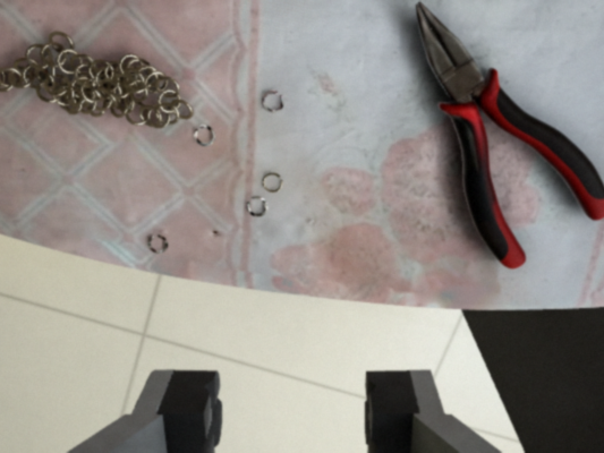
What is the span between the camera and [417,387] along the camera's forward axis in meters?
0.12

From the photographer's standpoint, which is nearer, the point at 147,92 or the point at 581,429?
the point at 147,92

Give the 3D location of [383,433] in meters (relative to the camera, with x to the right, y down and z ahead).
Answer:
(0.017, 0.042, 0.115)

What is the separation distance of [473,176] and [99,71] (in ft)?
0.51

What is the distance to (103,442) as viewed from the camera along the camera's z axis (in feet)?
0.35

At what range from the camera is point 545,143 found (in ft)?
0.73

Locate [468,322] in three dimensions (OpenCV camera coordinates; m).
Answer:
(0.210, 0.121, 0.714)

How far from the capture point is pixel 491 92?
21.7 cm

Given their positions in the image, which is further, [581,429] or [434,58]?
[581,429]

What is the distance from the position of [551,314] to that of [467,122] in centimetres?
45.8

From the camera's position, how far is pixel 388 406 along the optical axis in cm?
11.5

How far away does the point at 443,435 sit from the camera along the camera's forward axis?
0.347 ft

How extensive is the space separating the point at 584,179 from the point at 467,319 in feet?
1.71

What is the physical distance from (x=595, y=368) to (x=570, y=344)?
0.150 feet

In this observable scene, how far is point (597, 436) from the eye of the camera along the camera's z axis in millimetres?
460

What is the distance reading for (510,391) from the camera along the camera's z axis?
0.57 metres
